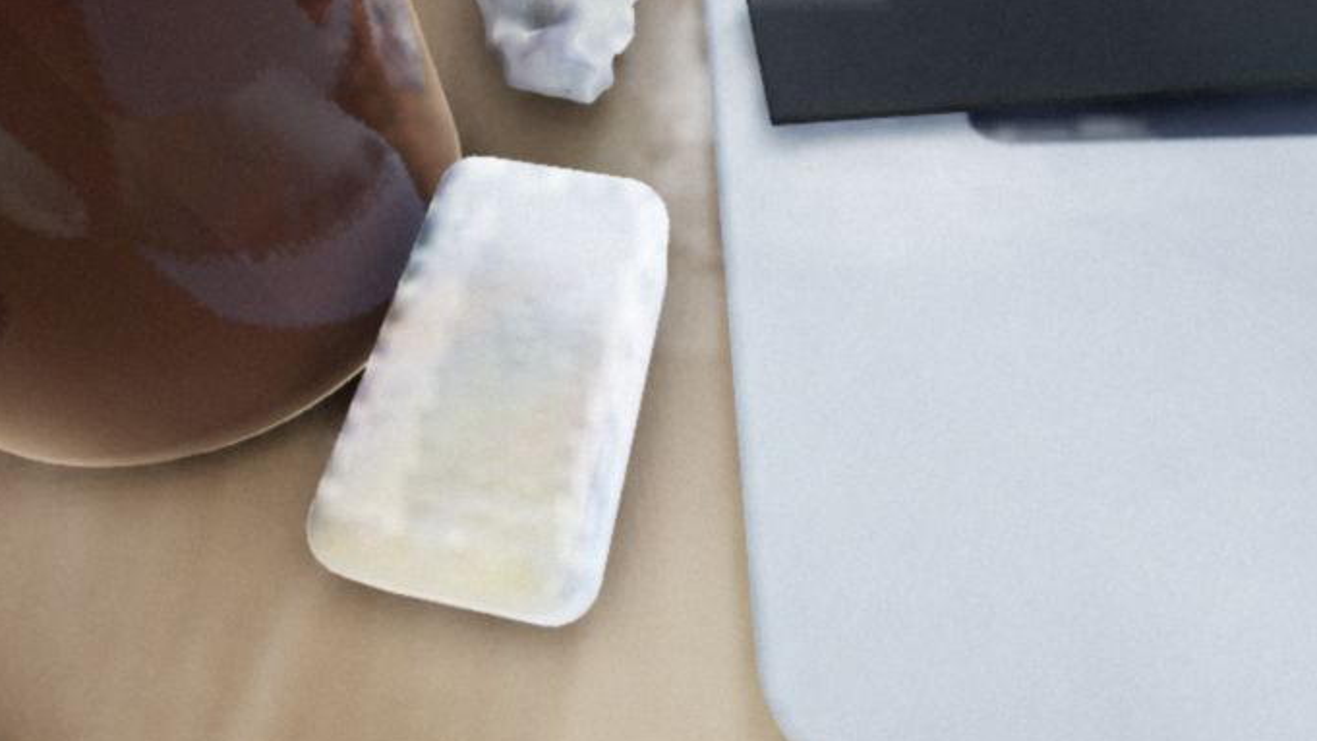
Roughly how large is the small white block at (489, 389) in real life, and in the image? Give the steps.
True span ~ 4.4 cm
Endpoints: (442, 603), (540, 164)
Span in the image = sqrt((540 - 442)**2 + (603 - 164)**2) = 450 px
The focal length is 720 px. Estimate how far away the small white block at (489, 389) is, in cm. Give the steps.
Distance from the camera = focal length * true span / span in the image = 720 * 4.4 / 450 = 7.0 cm
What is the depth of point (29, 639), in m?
0.08
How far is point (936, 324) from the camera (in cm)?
9.0
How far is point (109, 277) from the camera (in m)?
0.06
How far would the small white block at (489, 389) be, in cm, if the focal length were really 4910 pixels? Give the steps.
Distance from the camera = focal length * true span / span in the image = 4910 * 4.4 / 450 = 48.0 cm
